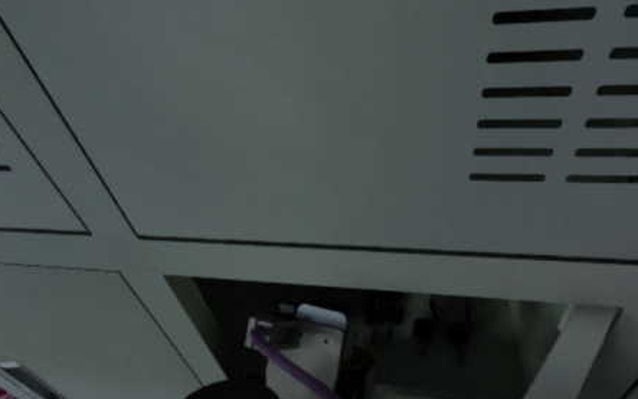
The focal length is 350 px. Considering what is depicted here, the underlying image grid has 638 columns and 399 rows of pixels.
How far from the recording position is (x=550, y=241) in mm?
144

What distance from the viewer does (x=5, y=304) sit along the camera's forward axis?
1.001ft

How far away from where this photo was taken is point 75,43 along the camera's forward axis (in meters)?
0.150

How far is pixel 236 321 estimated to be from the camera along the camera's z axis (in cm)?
33.9

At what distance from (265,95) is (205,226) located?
3.35 inches

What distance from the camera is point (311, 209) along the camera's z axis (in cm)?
16.8

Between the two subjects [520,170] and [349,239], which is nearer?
[520,170]

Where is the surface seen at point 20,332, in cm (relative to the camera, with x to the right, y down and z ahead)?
(-25.9, 11.9, 33.2)

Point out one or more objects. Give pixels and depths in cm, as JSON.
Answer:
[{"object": "locker key", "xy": [376, 316], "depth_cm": 41.3}]

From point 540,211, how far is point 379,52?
0.303ft

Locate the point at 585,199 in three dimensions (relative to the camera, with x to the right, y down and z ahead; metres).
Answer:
(0.108, 0.000, 0.129)

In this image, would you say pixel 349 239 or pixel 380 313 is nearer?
pixel 349 239

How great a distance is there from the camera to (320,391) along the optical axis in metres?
0.175

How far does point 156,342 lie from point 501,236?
27.3 centimetres

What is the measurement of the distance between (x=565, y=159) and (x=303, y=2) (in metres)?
0.109

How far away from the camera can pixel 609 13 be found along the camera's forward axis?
0.318 feet

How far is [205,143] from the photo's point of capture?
16.1 cm
